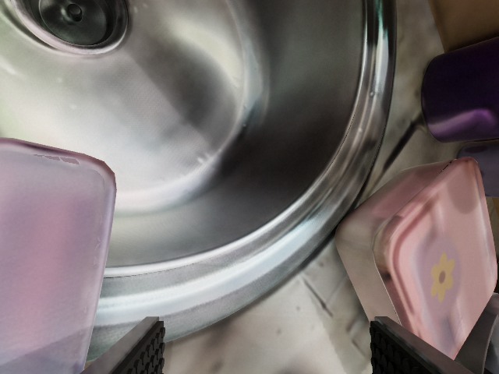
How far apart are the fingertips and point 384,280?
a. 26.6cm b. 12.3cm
b. 12.3cm
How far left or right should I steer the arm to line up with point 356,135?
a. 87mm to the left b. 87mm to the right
b. 87mm to the right
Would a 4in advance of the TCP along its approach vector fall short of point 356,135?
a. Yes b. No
a. Yes
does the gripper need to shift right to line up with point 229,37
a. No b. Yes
a. No
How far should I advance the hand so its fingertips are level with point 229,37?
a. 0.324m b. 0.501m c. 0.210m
c. 0.210m
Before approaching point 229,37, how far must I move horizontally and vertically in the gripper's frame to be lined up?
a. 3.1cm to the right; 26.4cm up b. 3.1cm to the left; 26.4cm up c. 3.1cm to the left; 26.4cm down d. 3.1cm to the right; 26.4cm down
b. 3.1cm to the left; 26.4cm up
